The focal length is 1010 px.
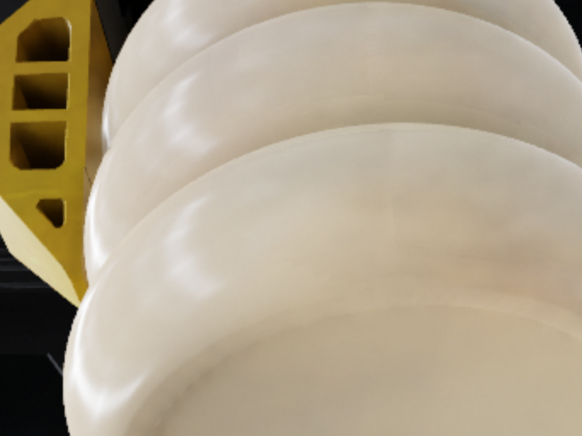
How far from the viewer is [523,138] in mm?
156

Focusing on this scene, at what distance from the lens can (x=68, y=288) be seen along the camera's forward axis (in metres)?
0.20

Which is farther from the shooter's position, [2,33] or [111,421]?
[2,33]

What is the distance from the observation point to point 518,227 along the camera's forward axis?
131 mm

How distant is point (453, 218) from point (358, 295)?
1.6cm

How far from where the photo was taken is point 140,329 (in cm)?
14.0

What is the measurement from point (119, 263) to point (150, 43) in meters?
0.06

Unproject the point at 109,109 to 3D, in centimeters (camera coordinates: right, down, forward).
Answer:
(-3.5, -2.1, 20.0)

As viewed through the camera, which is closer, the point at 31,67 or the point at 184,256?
the point at 184,256

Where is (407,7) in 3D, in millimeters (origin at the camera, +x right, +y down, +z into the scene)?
(19, -34, 162)

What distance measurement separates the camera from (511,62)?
0.518 ft

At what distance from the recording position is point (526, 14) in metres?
0.18

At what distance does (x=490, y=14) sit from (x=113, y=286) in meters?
0.08

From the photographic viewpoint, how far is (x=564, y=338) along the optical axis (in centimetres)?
14.0

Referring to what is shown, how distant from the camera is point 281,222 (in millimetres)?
131

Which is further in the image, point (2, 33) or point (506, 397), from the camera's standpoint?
point (2, 33)

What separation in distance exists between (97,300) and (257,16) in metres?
0.06

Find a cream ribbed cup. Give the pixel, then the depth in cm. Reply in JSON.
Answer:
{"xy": [368, 198], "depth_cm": 13.0}
